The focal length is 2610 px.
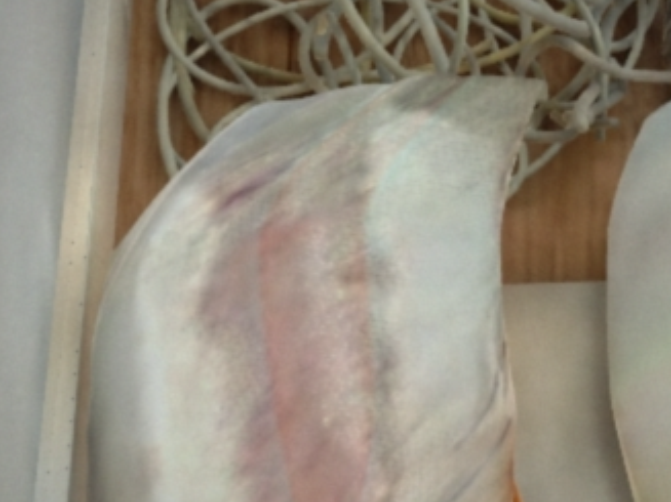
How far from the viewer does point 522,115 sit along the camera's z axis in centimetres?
78.9

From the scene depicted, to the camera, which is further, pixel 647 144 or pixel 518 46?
pixel 518 46

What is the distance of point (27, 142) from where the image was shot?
742 mm

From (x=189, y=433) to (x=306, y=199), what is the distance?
8.4 centimetres

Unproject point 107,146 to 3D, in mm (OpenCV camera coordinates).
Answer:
(-75, -35, 865)

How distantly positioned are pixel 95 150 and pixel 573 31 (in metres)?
0.16

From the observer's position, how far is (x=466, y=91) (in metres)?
0.79

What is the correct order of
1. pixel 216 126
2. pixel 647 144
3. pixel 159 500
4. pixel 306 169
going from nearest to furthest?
1. pixel 159 500
2. pixel 306 169
3. pixel 647 144
4. pixel 216 126

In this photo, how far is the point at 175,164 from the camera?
0.89 meters

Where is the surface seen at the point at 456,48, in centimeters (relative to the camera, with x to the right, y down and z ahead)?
(3.8, -6.3, 81.5)

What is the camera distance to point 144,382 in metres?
0.74

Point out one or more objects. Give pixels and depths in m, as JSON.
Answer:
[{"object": "tangled white cables", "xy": [600, 95], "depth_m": 0.874}]

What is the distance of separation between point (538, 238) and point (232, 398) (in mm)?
176

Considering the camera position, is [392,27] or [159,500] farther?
[392,27]

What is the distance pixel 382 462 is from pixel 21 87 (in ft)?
0.48

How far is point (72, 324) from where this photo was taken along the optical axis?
78.8 centimetres

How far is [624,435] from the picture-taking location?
76.4 cm

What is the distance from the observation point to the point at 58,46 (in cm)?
81.3
